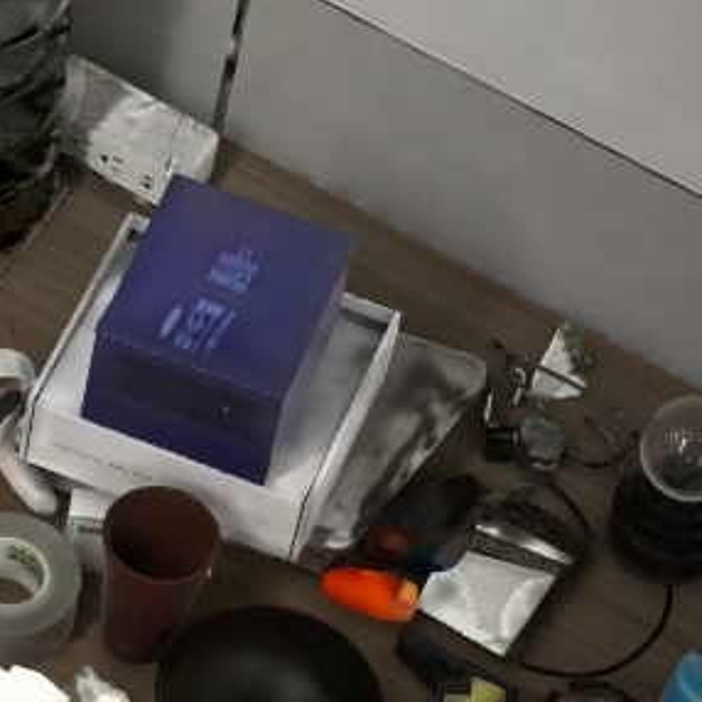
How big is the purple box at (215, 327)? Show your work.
Actual span ~ 20.3 cm
Endpoints: (168, 451), (262, 204)
Span in pixels = sqrt((262 - 168)**2 + (451 - 204)**2) = 264 px
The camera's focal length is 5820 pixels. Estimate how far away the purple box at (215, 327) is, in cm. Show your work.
Depth = focal length * actual span / span in pixels = 5820 * 20.3 / 264 = 447.5 cm
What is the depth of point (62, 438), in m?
4.45
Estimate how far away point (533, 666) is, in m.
4.49
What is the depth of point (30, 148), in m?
4.68
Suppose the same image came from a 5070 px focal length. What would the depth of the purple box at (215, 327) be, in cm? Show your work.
Depth = focal length * actual span / span in pixels = 5070 * 20.3 / 264 = 389.9 cm
